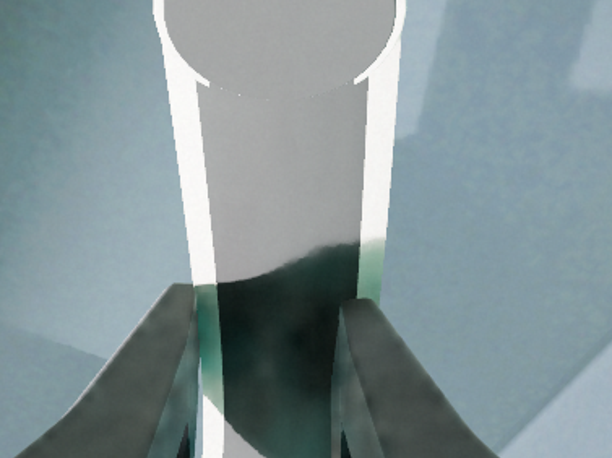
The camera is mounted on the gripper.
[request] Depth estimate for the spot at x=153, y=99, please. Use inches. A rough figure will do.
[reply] Around 6 in.
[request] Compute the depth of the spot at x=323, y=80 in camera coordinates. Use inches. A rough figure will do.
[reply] 3 in, roughly.
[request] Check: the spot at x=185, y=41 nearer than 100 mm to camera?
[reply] yes
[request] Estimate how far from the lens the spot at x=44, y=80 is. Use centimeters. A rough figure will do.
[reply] Maybe 16 cm.
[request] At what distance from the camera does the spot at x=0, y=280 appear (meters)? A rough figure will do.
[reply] I'd estimate 0.18 m.
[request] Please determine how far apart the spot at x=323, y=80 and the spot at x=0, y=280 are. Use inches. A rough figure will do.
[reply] approx 4 in
